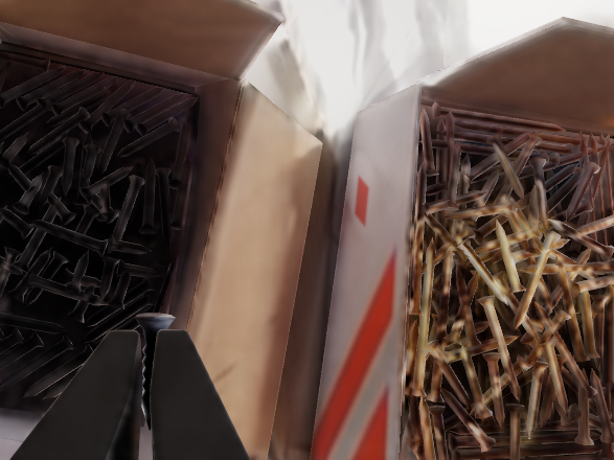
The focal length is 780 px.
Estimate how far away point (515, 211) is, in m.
0.236
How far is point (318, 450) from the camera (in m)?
0.259
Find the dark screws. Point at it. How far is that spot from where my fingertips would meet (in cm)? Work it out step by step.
Where the fingertips would meet: at (145, 359), depth ≈ 10.8 cm
Dark screws: at (38, 253), depth ≈ 23.1 cm
Ahead = object depth - fingertip depth = 23.1 - 10.8 = 12.3 cm
Right of the fingertips ≈ -4.2 cm
Down from the fingertips ≈ 0.0 cm
Straight-line distance = sqrt(ahead^2 + right^2 + down^2) = sqrt(12.3^2 + (-4.2)^2 + 0.0^2) = 13.0 cm
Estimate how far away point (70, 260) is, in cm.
23.2
